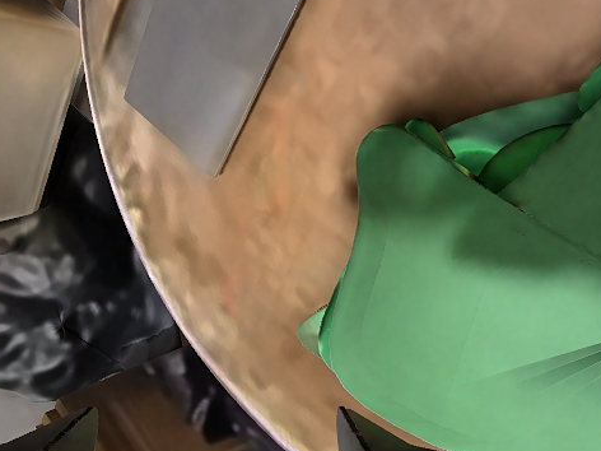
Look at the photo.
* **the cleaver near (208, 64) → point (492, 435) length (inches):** 7.0
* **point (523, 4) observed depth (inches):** 8.2
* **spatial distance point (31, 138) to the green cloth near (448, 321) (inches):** 12.3
